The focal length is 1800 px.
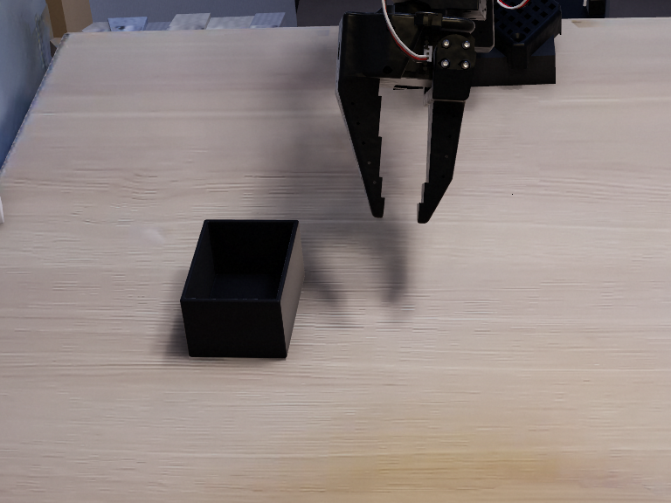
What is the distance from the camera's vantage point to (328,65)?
3.745 feet

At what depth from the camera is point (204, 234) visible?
0.939 metres

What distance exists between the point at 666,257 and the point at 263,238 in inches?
8.41

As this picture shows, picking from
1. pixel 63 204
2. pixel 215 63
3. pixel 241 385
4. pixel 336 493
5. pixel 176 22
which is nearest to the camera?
pixel 336 493

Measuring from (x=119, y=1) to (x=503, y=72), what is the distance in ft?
2.086

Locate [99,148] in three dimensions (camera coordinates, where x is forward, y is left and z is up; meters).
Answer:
(1.082, 0.141, 0.061)

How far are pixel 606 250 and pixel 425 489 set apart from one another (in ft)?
0.668

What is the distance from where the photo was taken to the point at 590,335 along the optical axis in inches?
35.66

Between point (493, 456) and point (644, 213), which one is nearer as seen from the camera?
point (493, 456)

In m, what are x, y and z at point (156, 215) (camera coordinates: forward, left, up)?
(1.021, 0.101, 0.020)

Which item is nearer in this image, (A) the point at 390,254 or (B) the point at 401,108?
(A) the point at 390,254

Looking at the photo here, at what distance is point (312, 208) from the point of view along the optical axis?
101.5 cm

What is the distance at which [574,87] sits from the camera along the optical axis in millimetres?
1098

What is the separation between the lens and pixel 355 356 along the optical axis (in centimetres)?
90.6

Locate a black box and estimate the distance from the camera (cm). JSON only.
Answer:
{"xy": [239, 315], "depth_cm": 89.5}

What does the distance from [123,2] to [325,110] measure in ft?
2.012

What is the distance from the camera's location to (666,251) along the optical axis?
3.142ft

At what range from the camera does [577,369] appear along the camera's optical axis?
88.5 centimetres
